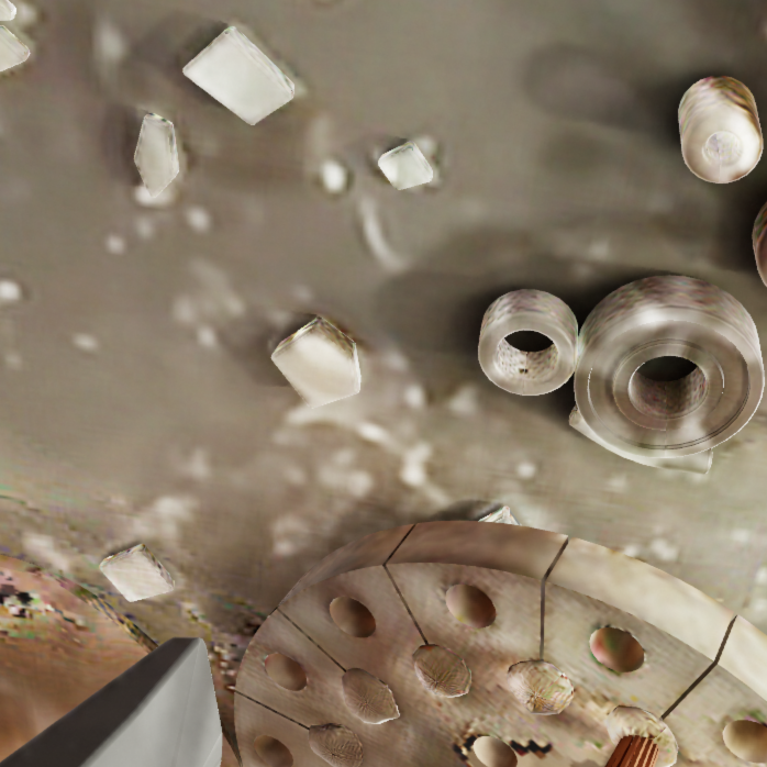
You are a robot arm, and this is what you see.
The left/right displacement of the bearing relative to the tool tip is 1.4 cm right.
The arm's lateral step to align the jaws with the small metal cylinder is 1.6 cm right.
Of the surface at (x=345, y=653) and the surface at (x=498, y=642), the fingers are closer to the surface at (x=498, y=642).
The gripper's remaining advance to be level with the bearing is 9.0 cm.
